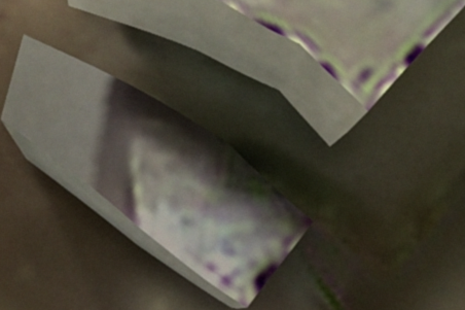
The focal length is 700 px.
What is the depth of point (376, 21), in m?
0.223
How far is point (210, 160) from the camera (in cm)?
23.0
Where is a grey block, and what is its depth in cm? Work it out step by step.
Location: (136, 182)
Edge pixels: (12, 76), (281, 262)
Size in pixels = sqrt((281 - 12)**2 + (262 - 76)**2) = 327 px
Actual size ~ 10.6 cm
Distance from the camera = focal length * actual size / size in pixels = 700 * 10.6 / 327 = 22.7 cm
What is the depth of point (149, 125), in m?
0.228
